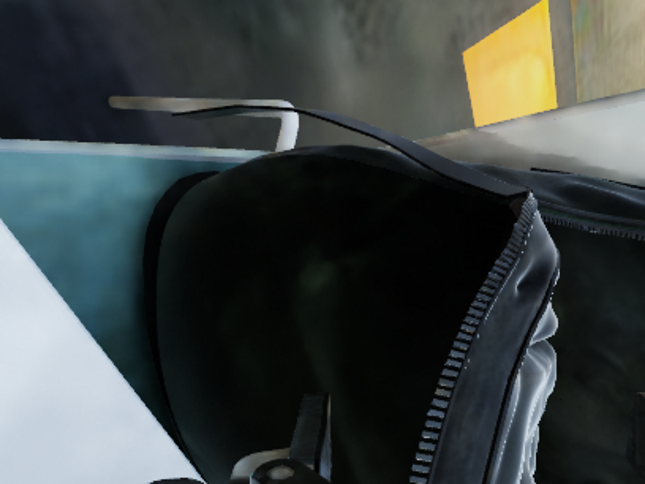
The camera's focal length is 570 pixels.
1. Depth estimate for point (516,421), please.
(A) 7.8 inches
(B) 27.3 inches
(C) 14.6 inches
A
2. Point (463,106) or point (245,381): which one is farther away from the camera?
(A) point (245,381)
(B) point (463,106)
B
3. Work out whether point (547,283) or point (514,201) is the more distant one.
(A) point (514,201)
(B) point (547,283)
A
